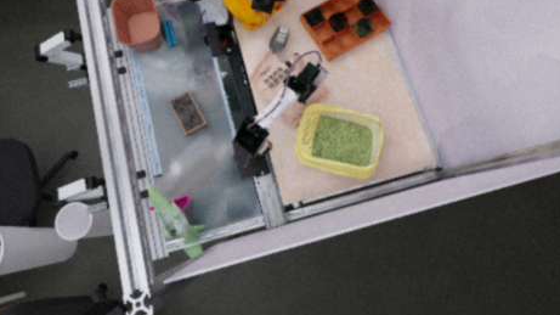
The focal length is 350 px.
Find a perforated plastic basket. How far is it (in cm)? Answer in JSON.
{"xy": [126, 22], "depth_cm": 175.4}
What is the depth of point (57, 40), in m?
1.414
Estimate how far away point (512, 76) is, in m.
1.049
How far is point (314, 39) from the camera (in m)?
1.713
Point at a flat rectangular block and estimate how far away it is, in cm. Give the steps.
Position in the image: (180, 105)
Endpoints: (178, 96), (197, 131)
Apparent size = √((197 − 178)² + (131 − 96)²) = 40 px
Physical size ≈ 19.1 cm
Distance from the camera = focal length × physical size / apparent size = 350 × 19.1 / 40 = 167.1 cm
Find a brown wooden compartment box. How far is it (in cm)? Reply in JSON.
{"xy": [348, 1], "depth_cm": 176.4}
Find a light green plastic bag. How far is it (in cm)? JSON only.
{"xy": [174, 213], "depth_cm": 129.3}
